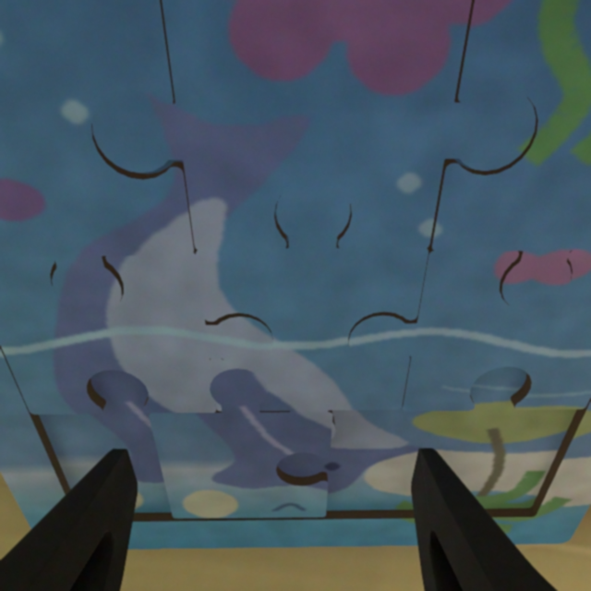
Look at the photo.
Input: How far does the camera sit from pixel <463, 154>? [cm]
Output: 7
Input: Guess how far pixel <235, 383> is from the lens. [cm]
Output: 10
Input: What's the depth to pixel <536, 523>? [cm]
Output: 13
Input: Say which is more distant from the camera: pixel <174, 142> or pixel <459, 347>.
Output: pixel <459, 347>
